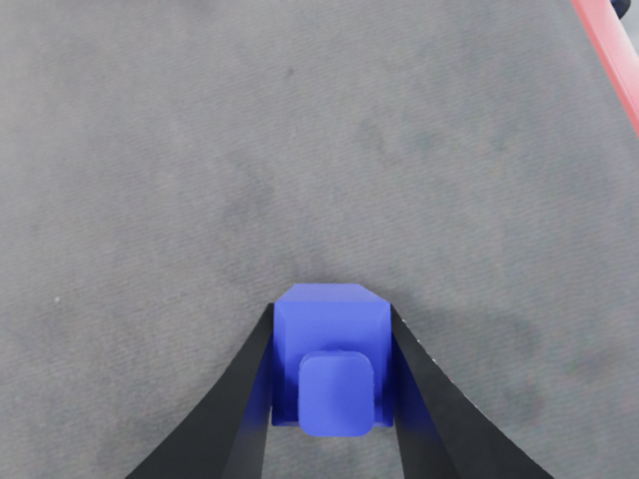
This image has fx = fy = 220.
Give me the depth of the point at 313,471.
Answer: Around 15.4 centimeters
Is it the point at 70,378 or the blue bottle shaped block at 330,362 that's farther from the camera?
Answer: The point at 70,378
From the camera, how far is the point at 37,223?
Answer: Around 18.1 centimeters
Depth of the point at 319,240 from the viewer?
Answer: Around 16.9 centimeters
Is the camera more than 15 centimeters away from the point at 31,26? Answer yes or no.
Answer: Yes
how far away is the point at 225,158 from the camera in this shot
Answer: Around 17.8 centimeters
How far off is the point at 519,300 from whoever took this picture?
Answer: Around 15.8 centimeters
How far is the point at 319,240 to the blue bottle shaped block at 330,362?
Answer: Around 11.1 centimeters
